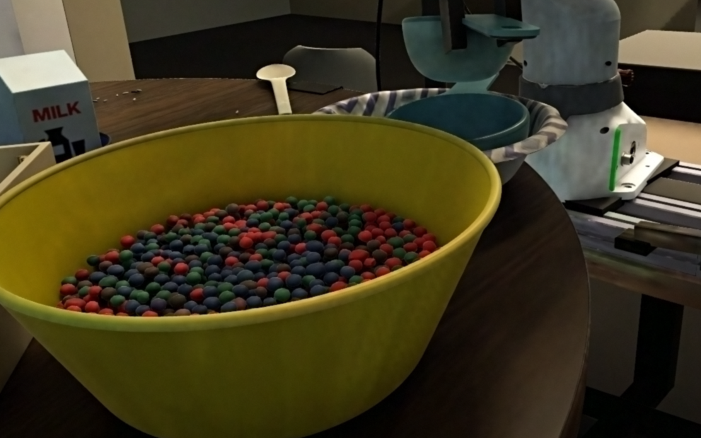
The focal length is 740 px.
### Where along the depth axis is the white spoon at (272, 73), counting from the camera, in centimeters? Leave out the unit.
70.4

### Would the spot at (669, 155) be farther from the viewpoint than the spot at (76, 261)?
Yep

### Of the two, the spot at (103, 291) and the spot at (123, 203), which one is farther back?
spot at (123, 203)

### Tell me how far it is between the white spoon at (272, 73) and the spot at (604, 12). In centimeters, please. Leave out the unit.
38.6

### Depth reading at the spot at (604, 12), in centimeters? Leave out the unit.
81.6

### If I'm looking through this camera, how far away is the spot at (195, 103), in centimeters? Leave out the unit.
64.4

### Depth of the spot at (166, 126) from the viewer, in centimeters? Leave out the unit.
58.0

